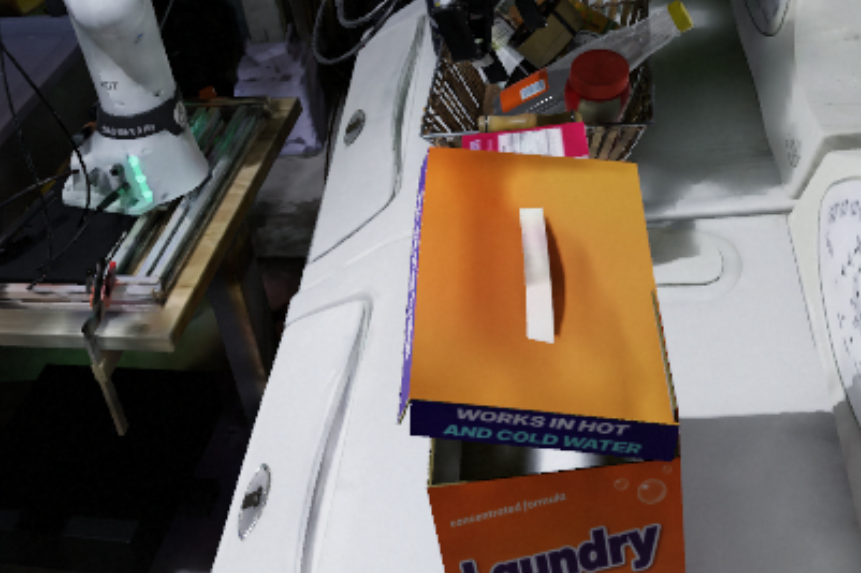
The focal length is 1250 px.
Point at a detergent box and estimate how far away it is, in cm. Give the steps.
Position in the image: (559, 335)
Edge pixels: (410, 430), (677, 418)
Apparent size = sqrt((677 - 410)**2 + (430 - 418)**2) = 267 px
Real size ~ 15.5 cm
Distance = focal length * real size / apparent size = 1250 * 15.5 / 267 = 72.6 cm
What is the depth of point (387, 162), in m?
1.585
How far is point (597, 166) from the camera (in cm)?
94.4
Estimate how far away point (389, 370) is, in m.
1.223
